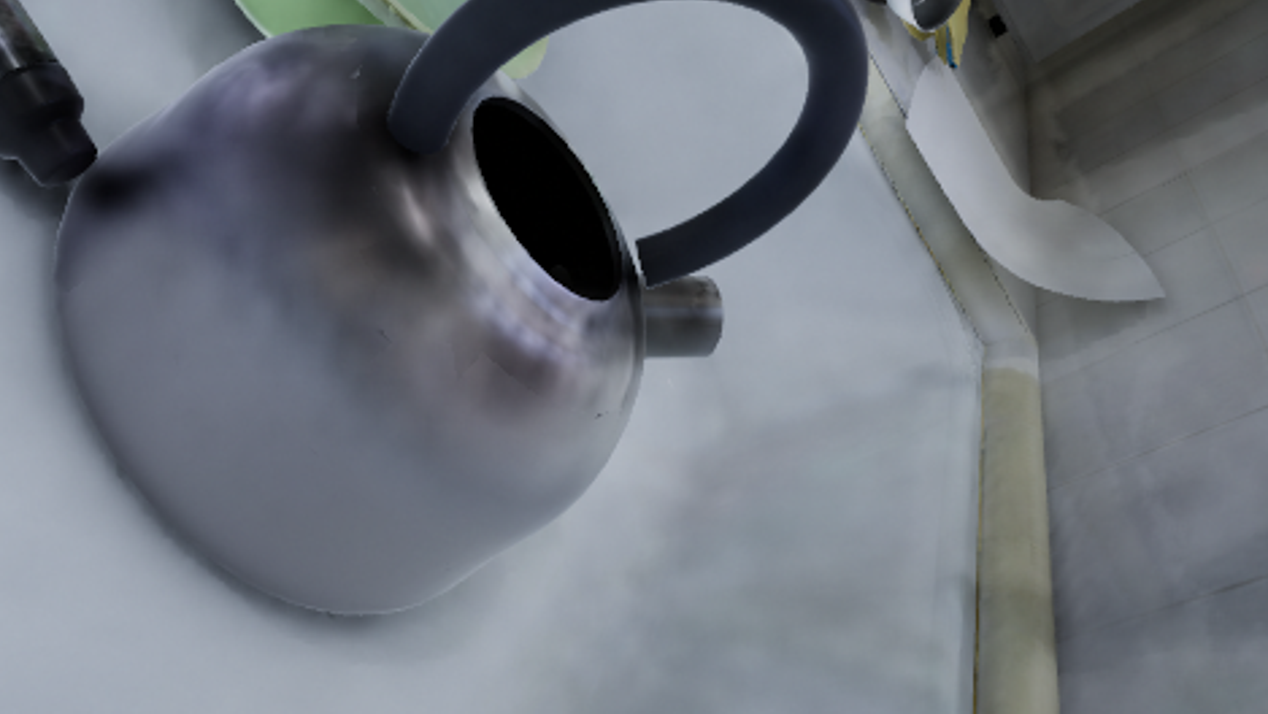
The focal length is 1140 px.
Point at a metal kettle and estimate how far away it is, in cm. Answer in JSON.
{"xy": [398, 350], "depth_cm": 31.1}
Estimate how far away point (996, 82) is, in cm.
97.6
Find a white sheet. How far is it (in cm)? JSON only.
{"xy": [939, 106], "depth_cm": 66.6}
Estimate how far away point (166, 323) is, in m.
0.322
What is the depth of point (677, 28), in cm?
57.2
